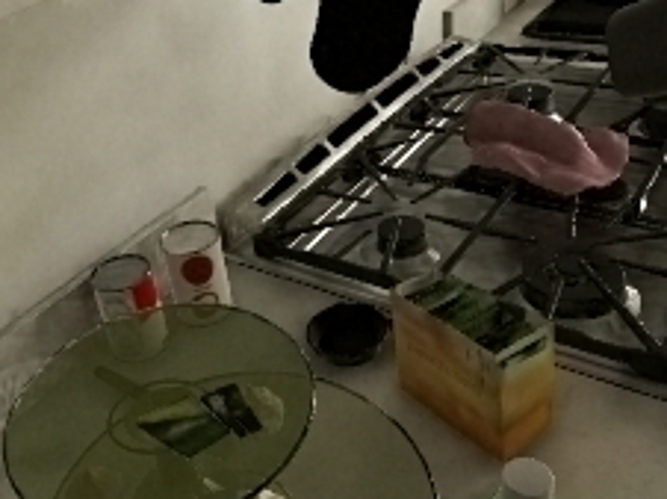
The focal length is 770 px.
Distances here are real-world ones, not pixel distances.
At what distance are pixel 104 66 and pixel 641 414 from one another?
2.204 feet

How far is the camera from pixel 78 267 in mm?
896

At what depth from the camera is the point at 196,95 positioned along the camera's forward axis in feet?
3.28

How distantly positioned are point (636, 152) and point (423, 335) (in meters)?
0.70

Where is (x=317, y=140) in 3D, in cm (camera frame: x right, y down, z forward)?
(-2.9, -17.0, 119.6)

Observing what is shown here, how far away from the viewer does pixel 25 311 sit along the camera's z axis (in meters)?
0.84

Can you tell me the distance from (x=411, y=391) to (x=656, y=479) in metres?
0.23

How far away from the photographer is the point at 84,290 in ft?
2.92

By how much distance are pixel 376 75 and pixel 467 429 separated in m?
0.36

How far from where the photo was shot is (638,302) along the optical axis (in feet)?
3.19

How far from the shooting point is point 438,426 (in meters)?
0.80

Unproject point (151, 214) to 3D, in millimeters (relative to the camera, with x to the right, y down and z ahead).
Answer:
(-238, -46, 983)

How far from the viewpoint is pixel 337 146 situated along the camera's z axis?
1208 millimetres

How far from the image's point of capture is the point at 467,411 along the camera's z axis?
2.481 feet
